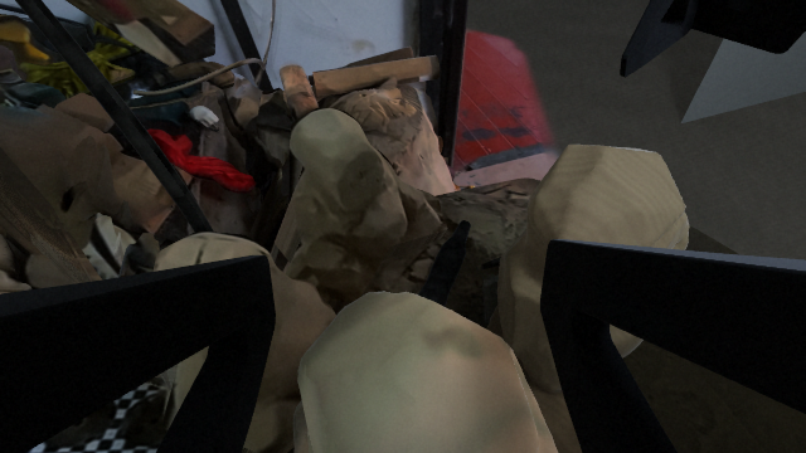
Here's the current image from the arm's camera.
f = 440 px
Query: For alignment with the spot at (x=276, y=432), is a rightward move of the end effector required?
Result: No.
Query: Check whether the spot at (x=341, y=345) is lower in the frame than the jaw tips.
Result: Yes.
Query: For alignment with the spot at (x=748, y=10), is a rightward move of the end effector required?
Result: Yes.
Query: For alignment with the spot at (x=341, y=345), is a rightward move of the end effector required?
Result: No.
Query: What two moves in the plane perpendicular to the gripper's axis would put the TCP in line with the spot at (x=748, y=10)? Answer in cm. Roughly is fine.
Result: Move the gripper 19cm right and 6cm up.
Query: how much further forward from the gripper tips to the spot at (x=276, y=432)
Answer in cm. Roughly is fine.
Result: I'd say 11cm.
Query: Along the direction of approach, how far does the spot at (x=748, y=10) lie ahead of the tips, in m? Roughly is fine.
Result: Looks like 0.20m.
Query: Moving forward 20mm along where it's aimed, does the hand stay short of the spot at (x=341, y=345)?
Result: No.
